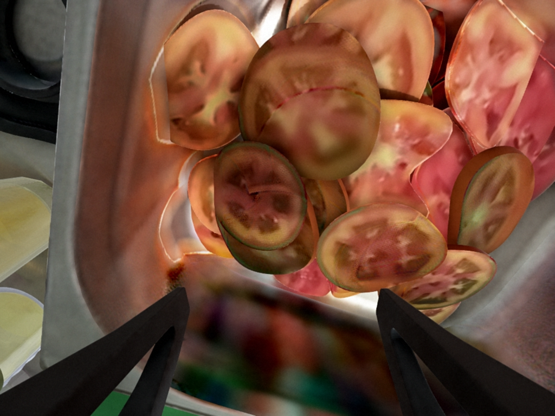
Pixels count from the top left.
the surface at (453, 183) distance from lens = 154 millimeters.
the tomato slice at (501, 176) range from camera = 150 millimeters.
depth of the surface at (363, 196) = 152 millimeters.
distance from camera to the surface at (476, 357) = 61 millimeters.
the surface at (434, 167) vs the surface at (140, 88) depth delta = 42 millimeters.
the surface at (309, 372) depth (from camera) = 172 millimeters.
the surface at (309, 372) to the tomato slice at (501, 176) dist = 171 millimeters.
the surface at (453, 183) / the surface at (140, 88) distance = 173 millimeters.
